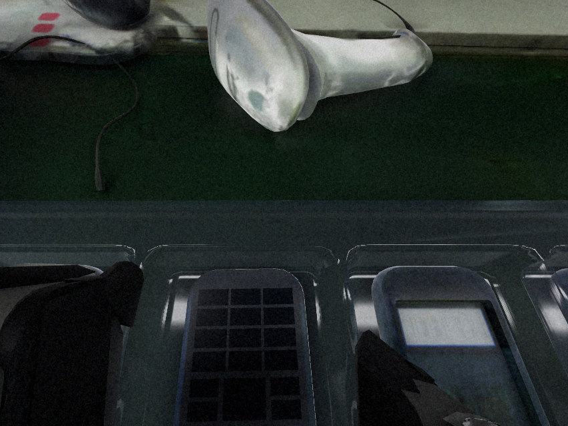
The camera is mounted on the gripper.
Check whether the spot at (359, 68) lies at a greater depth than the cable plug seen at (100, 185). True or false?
true

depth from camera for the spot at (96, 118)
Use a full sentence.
In this image, the depth of the spot at (96, 118) is roughly 6.1 inches.

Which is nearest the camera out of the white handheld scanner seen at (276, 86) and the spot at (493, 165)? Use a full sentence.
Comparing the white handheld scanner seen at (276, 86) with the spot at (493, 165), the nearer to the camera is the white handheld scanner seen at (276, 86).

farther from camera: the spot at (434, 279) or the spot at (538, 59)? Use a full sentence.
Looking at the spot at (434, 279) and the spot at (538, 59), the one further back is the spot at (538, 59).

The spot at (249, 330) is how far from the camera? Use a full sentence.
The camera sees the spot at (249, 330) at a depth of 3.7 inches.

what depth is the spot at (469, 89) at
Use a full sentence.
The spot at (469, 89) lies at roughly 8.0 inches from the camera.

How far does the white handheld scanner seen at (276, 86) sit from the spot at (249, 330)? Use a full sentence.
The segment joining the spot at (249, 330) and the white handheld scanner seen at (276, 86) has a length of 5.0 inches.

